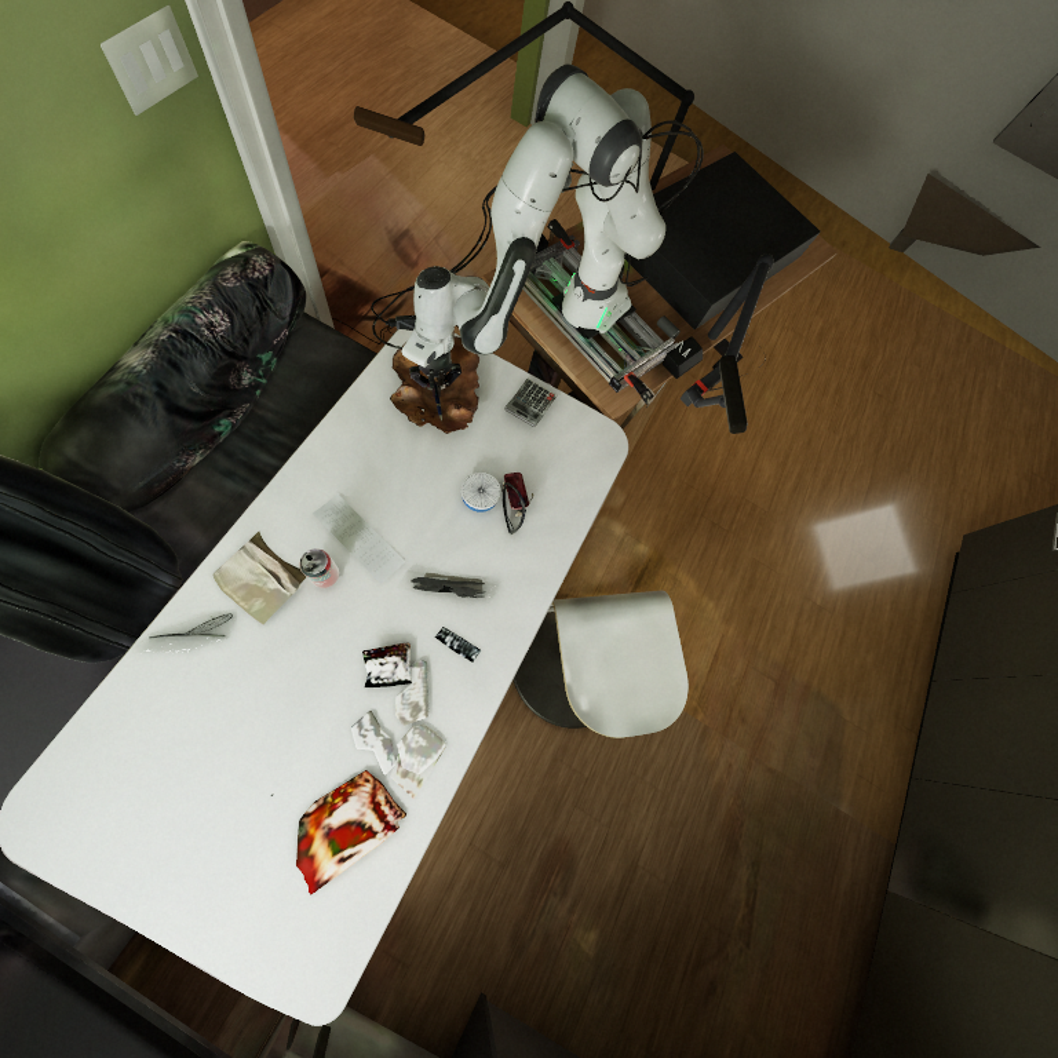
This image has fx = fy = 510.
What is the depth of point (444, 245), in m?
2.528
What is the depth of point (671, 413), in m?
2.451
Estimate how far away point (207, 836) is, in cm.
101.2
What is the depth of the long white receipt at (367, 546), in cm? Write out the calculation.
Real size ≈ 24.6 cm
Edge pixels: (325, 503), (393, 572)
Size in pixels = √((393 - 325)² + (572 - 503)²) = 97 px
Distance = focal length · real size / size in pixels = 510 · 24.6 / 97 = 129.3 cm
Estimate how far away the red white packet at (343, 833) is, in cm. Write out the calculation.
Real size ≈ 14.6 cm
Edge pixels: (317, 799), (361, 858)
Size in pixels = √((361 - 317)² + (858 - 799)²) = 74 px
Distance = focal length · real size / size in pixels = 510 · 14.6 / 74 = 100.6 cm
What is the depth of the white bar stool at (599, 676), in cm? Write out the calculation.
Real size ≈ 37.9 cm
Edge pixels: (592, 596), (605, 735)
Size in pixels = √((605 - 592)² + (735 - 596)²) = 140 px
Distance = focal length · real size / size in pixels = 510 · 37.9 / 140 = 138.1 cm
